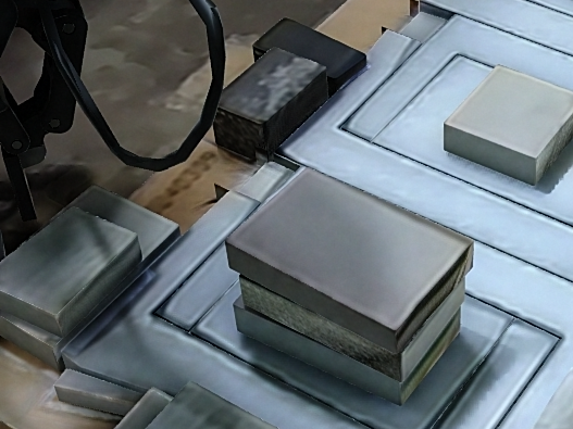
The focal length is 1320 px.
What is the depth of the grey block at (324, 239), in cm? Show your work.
Physical span ≈ 8.4 cm
Endpoints: (260, 207), (443, 301)
Span in pixels = sqrt((443 - 260)^2 + (301 - 207)^2) = 206 px
Distance from the camera = focal length * physical span / span in pixels = 1320 * 8.4 / 206 = 53.8 cm
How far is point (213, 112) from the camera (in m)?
0.416
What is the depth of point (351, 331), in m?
0.507
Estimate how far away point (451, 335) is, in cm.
54.5
